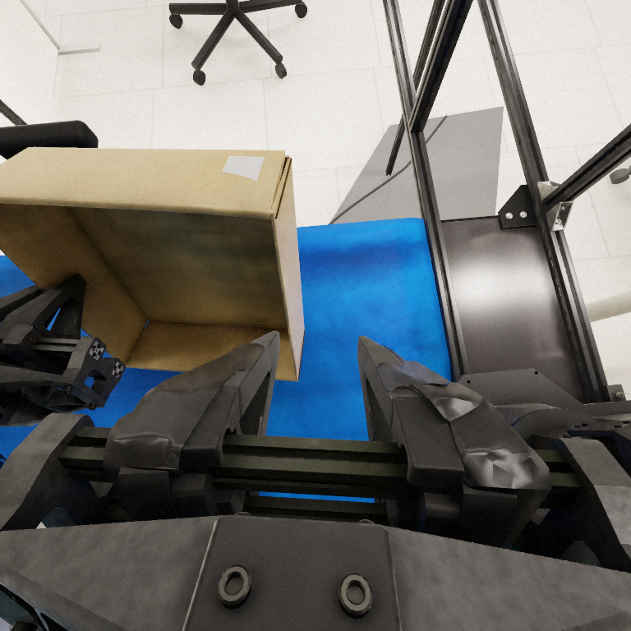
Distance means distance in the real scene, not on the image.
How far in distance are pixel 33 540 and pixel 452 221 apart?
1.734ft

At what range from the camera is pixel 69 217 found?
11.33 inches

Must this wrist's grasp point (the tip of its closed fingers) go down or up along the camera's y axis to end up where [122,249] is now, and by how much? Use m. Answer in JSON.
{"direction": "up", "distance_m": 0.077}

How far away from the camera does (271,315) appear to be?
38.4 cm

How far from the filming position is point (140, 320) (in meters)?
0.400

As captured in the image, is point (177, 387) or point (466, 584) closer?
point (466, 584)

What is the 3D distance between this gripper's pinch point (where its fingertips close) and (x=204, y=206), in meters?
0.105

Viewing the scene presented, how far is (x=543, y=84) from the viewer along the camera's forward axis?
4.669 feet

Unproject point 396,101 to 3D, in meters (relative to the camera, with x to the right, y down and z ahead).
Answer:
(0.355, -0.940, 1.421)

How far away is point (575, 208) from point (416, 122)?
120.5cm

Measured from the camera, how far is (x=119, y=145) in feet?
4.609

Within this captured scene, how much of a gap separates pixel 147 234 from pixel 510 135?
1.604m

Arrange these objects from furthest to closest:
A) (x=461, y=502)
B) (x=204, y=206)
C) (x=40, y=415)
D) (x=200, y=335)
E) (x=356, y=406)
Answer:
(x=356, y=406), (x=200, y=335), (x=40, y=415), (x=204, y=206), (x=461, y=502)

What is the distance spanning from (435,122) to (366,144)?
1.027 feet

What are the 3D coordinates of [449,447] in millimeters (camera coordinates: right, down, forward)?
(31, 30, 75)

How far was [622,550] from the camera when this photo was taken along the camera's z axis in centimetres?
6.6

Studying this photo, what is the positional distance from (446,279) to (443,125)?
126.7 cm

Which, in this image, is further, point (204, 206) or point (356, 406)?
point (356, 406)

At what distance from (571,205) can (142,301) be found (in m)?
0.567

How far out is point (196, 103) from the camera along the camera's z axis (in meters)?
1.444

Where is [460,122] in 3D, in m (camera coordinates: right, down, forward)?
(0.621, -0.825, 1.386)

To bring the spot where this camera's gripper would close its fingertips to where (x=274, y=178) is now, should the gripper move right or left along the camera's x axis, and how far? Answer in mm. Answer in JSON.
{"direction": "left", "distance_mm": 29}

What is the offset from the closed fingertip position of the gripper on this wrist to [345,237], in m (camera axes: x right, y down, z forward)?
(0.043, -0.127, 0.318)

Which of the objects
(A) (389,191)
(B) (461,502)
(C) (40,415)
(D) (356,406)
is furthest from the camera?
(A) (389,191)

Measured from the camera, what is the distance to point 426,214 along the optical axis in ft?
1.527

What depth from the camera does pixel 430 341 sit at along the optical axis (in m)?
0.443

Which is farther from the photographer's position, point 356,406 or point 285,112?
point 285,112
